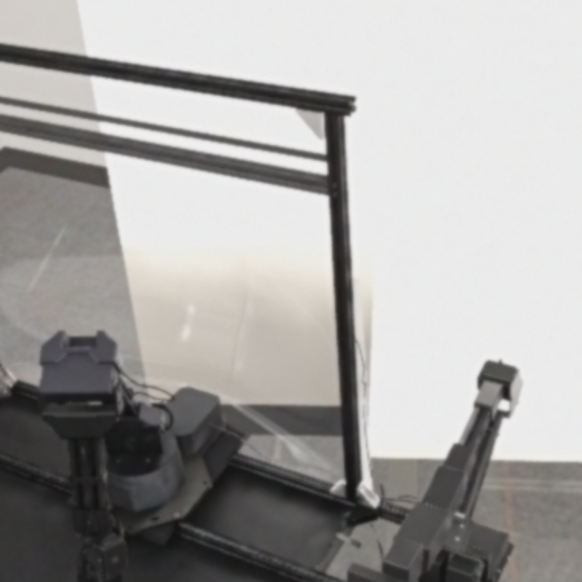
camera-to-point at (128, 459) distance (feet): 5.1
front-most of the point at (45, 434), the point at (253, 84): point at (253, 84)
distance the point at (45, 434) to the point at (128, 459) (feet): 0.9
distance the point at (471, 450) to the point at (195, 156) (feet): 1.7
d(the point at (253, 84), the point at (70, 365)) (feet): 1.4
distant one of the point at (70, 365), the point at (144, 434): point at (144, 434)
